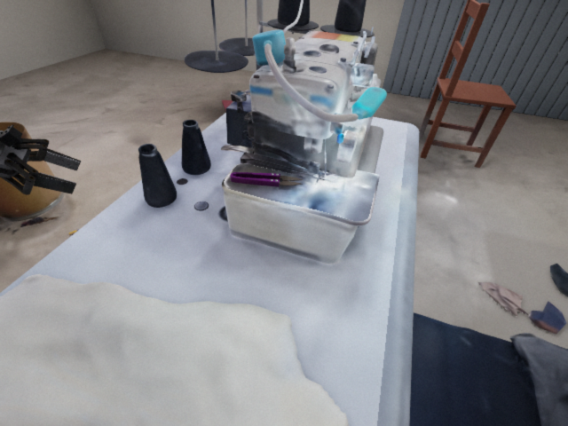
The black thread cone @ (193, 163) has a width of 4.6 cm.
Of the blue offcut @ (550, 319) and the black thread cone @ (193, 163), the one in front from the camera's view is the black thread cone.
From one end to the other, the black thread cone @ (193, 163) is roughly 10.9 cm.
